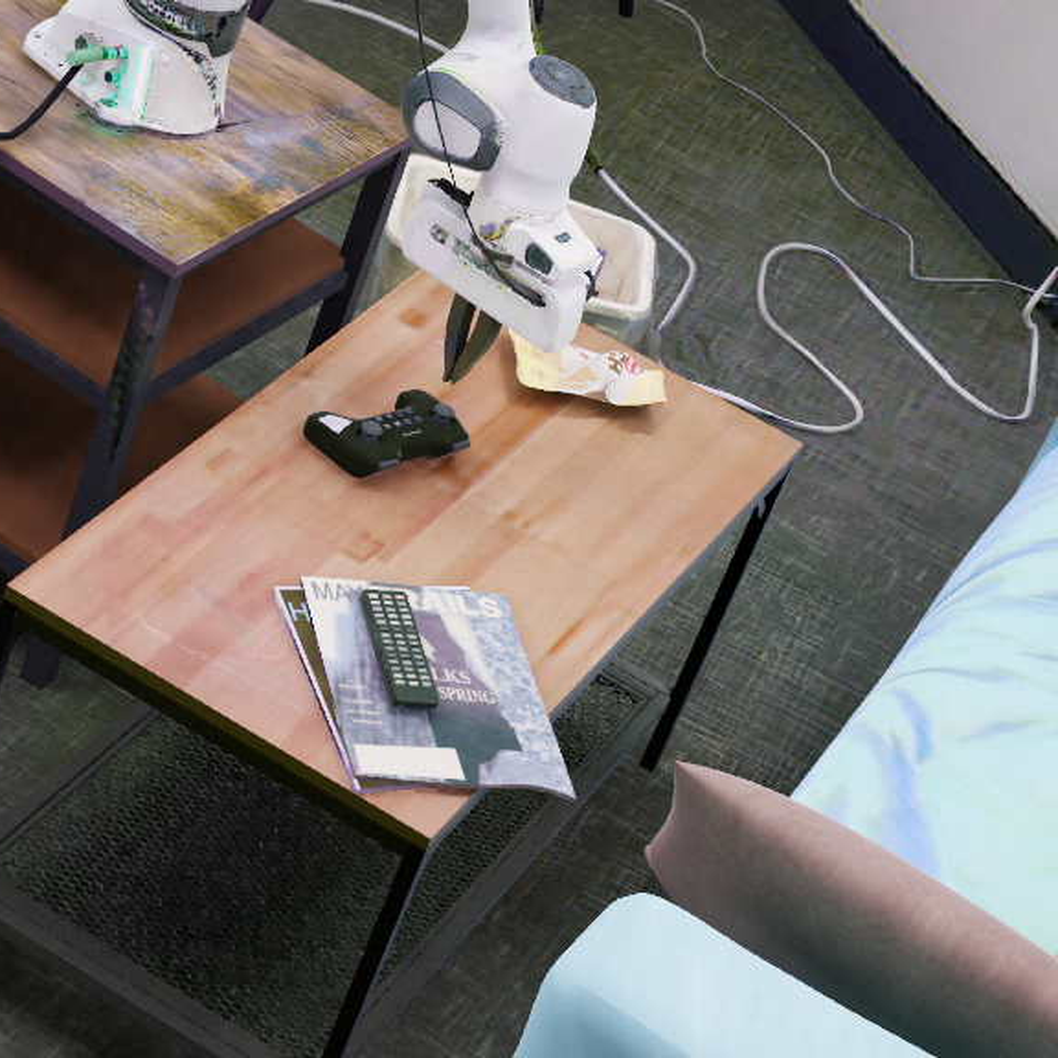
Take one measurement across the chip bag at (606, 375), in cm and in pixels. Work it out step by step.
Actual size ≈ 16.4 cm
Edge pixels: (516, 357), (664, 387)
Apparent size = sqrt((664 - 516)^2 + (387 - 357)^2) = 151 px
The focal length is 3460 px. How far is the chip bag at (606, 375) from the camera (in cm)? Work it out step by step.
Depth = focal length * actual size / apparent size = 3460 * 16.4 / 151 = 375.8 cm
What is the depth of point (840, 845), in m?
2.667
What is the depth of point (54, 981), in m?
3.401
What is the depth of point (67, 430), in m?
3.904
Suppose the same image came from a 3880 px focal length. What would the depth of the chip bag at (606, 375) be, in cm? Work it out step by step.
Depth = focal length * actual size / apparent size = 3880 * 16.4 / 151 = 421.4 cm
